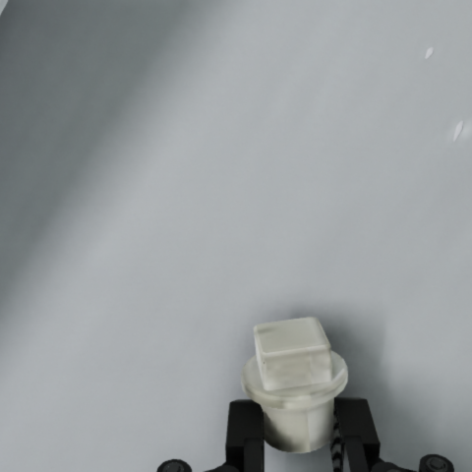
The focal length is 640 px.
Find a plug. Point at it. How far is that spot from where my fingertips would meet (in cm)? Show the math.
Where the fingertips would meet: at (296, 414), depth ~ 16.9 cm
Plug: at (277, 379), depth ~ 15.1 cm
Ahead = object depth - fingertip depth = 15.1 - 16.9 = -1.8 cm
Right of the fingertips ~ -0.6 cm
Down from the fingertips ~ -1.3 cm
Straight-line distance = sqrt(ahead**2 + right**2 + down**2) = sqrt((-1.8)**2 + (-0.6)**2 + (-1.3)**2) = 2.3 cm
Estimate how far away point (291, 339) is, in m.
0.155
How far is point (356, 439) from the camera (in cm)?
14.7
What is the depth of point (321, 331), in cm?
15.7
